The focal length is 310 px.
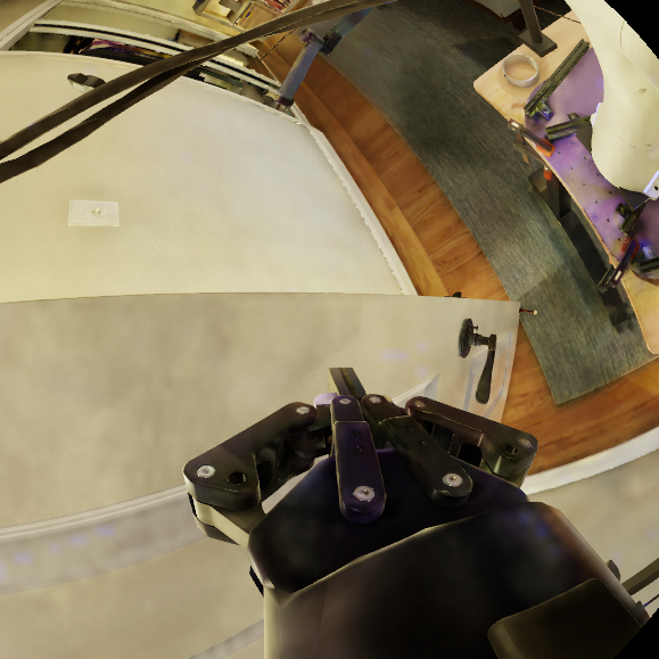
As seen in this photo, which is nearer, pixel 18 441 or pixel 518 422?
pixel 18 441

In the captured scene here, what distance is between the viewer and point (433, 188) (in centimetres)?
135.1

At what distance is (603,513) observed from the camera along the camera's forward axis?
0.578m

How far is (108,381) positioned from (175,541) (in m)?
0.110

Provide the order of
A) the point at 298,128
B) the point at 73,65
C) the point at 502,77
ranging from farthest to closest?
the point at 298,128 → the point at 73,65 → the point at 502,77

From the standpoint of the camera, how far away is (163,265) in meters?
0.619

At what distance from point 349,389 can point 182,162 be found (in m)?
0.983

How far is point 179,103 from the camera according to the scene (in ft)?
3.077

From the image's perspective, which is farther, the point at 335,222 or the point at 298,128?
the point at 298,128

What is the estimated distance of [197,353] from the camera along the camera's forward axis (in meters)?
0.141

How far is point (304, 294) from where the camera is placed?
190 millimetres

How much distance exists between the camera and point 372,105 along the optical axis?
1.483 metres

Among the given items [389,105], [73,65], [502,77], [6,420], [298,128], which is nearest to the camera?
[6,420]

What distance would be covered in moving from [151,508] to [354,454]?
13.5 centimetres

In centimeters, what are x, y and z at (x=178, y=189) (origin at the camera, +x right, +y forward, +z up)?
(-42.1, 74.4, 40.2)

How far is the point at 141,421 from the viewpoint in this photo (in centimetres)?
12.1

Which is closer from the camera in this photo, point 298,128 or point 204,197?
point 204,197

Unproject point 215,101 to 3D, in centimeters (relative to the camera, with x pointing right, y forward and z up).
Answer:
(-51.2, 112.5, 108.8)

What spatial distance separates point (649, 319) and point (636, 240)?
141 millimetres

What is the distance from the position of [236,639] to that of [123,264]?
67.8 cm

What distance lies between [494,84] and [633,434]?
4.428 feet

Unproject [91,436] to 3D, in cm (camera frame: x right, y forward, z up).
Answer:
(-10.3, 10.2, -4.7)

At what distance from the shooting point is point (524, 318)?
113.8cm
